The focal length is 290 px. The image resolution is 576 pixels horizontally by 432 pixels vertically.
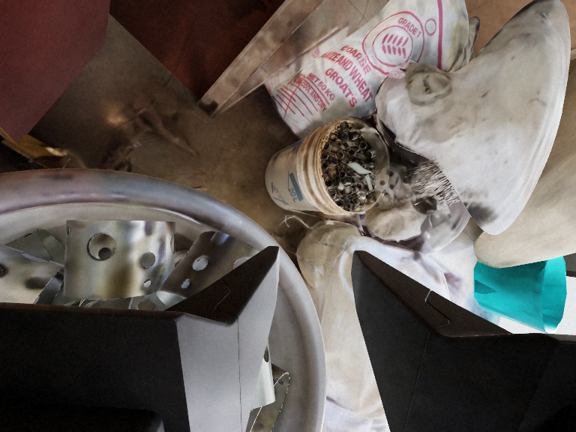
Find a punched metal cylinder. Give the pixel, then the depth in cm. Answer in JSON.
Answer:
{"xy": [103, 279], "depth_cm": 26.6}

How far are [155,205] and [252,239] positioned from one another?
0.324 feet

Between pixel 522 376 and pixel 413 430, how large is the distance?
36 mm

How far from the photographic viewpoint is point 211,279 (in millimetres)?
261

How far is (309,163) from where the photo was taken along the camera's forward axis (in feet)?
2.74

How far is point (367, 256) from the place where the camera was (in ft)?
0.32

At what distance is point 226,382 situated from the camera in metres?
0.05

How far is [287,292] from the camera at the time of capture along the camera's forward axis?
0.33m

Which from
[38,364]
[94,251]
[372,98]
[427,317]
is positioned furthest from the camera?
[372,98]

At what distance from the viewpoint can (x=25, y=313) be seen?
0.03 m

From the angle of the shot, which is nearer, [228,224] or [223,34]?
[228,224]

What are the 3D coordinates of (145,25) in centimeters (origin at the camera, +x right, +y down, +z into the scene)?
(-40.2, -53.5, 82.0)

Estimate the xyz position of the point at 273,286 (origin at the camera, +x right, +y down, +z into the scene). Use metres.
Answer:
(-0.004, 0.022, 0.090)

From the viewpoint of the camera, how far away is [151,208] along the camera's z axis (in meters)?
0.27

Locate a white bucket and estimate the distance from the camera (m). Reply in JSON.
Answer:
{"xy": [299, 178], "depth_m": 0.882}

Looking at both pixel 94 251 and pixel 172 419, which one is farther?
pixel 94 251

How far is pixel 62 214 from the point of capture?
309 mm

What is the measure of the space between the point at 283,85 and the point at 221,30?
0.30 meters

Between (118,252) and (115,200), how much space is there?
5.4cm
